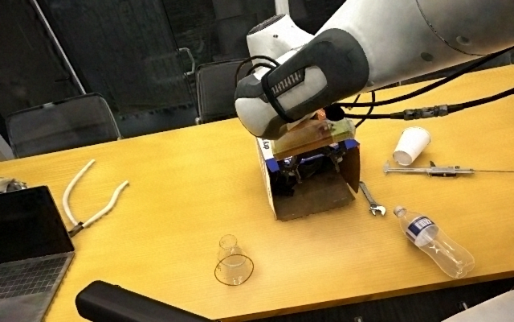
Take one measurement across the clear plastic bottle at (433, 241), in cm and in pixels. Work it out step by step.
Actual size ≈ 6.1 cm
Edges: (424, 251), (443, 231)
Size in the image = sqrt((443 - 424)^2 + (251 - 231)^2) = 28 px
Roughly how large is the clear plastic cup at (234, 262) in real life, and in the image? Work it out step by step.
Actual size ≈ 10.9 cm
Edges: (232, 285), (237, 239)
Size in the image = sqrt((237 - 232)^2 + (285 - 239)^2) = 46 px
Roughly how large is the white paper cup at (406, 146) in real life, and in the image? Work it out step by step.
Actual size ≈ 13.1 cm
Edges: (394, 160), (423, 129)
Size in the image = sqrt((423 - 394)^2 + (160 - 129)^2) = 42 px
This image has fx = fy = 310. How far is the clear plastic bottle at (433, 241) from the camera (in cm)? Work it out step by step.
Depth = focal length * actual size / size in the image = 310 * 6.1 / 28 = 67.5 cm
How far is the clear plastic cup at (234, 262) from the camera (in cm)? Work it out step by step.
Depth = focal length * actual size / size in the image = 310 * 10.9 / 46 = 73.5 cm
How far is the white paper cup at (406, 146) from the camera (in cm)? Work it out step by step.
Depth = focal length * actual size / size in the image = 310 * 13.1 / 42 = 96.7 cm
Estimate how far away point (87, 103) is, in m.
1.537
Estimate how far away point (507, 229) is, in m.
0.731
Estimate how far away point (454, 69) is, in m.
1.457
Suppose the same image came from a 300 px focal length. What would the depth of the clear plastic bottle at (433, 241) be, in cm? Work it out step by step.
Depth = focal length * actual size / size in the image = 300 * 6.1 / 28 = 65.4 cm
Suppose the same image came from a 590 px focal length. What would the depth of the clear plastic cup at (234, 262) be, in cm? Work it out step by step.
Depth = focal length * actual size / size in the image = 590 * 10.9 / 46 = 139.8 cm
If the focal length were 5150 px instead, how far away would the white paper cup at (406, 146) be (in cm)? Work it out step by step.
Depth = focal length * actual size / size in the image = 5150 * 13.1 / 42 = 1606.3 cm
